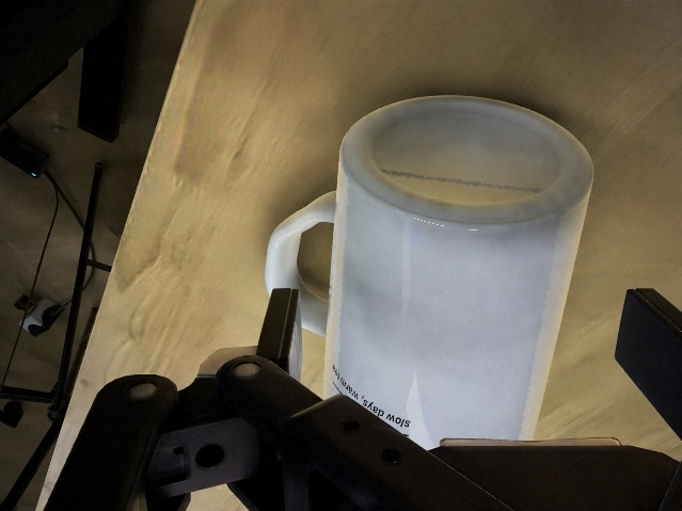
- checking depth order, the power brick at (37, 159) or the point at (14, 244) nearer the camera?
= power brick at (37, 159)
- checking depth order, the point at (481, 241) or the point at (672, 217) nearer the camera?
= point at (481, 241)
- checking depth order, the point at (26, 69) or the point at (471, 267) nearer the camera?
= point at (471, 267)
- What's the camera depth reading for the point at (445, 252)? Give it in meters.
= 0.145
